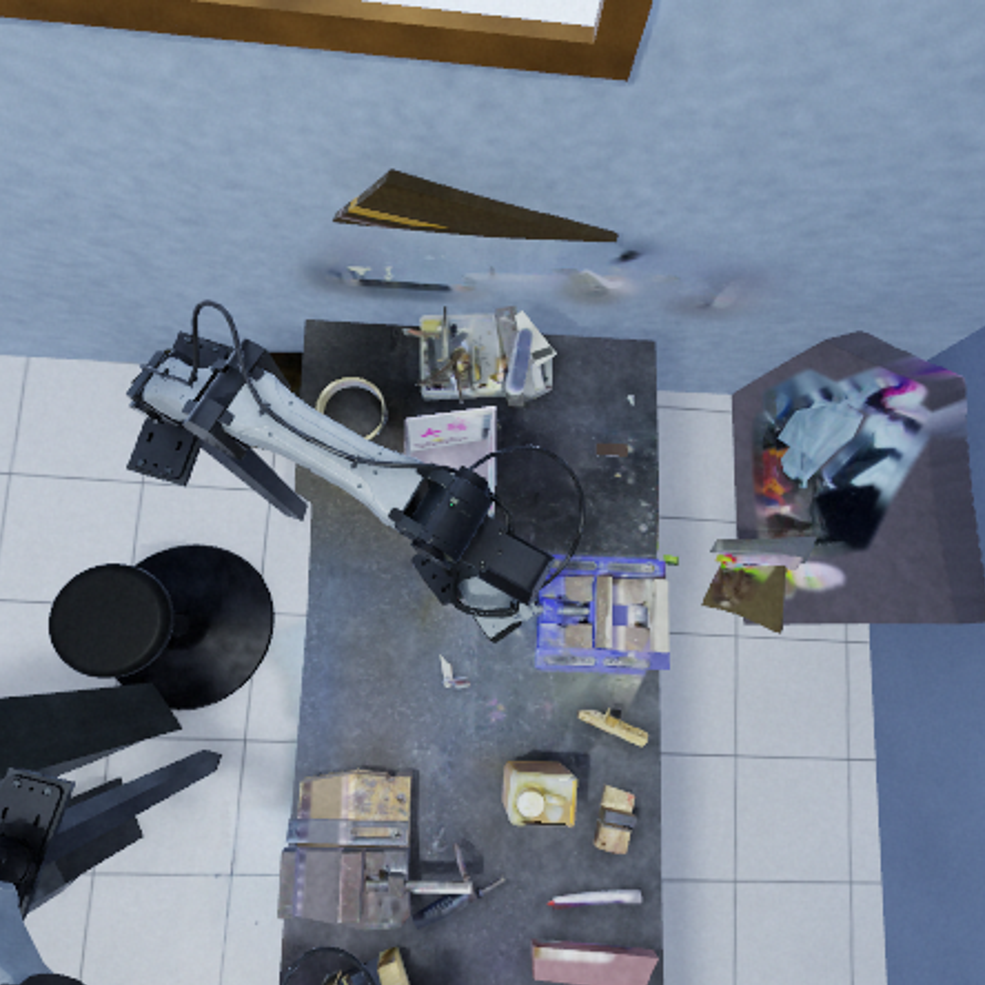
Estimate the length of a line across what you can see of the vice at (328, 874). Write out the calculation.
Physical span ≈ 15.3 cm
Edge pixels: (279, 874), (407, 874)
Apparent span = 407 − 279 = 128 px
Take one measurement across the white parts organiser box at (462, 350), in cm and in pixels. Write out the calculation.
Physical span ≈ 12.7 cm
Edge pixels: (461, 315), (464, 398)
Apparent span = √((464 − 461)² + (398 − 315)²) = 83 px
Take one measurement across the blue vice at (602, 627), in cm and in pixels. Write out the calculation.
Physical span ≈ 15.8 cm
Edge pixels: (602, 667), (604, 557)
Apparent span = √((604 − 602)² + (667 − 557)²) = 110 px
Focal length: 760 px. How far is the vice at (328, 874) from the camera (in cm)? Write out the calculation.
Depth = focal length × physical span / apparent span = 760 × 15.3 / 128 = 90.8 cm
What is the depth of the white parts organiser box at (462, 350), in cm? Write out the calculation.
Depth = focal length × physical span / apparent span = 760 × 12.7 / 83 = 116.3 cm
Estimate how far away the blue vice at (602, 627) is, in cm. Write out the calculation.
Depth = focal length × physical span / apparent span = 760 × 15.8 / 110 = 109.2 cm
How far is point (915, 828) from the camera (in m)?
1.81
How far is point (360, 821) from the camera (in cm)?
97.4
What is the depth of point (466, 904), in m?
1.00
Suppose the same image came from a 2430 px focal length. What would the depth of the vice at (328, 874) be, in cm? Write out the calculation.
Depth = focal length × physical span / apparent span = 2430 × 15.3 / 128 = 290.5 cm
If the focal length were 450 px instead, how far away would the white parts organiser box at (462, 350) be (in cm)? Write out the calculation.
Depth = focal length × physical span / apparent span = 450 × 12.7 / 83 = 68.9 cm
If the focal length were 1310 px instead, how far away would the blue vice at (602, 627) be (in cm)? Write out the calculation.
Depth = focal length × physical span / apparent span = 1310 × 15.8 / 110 = 188.2 cm
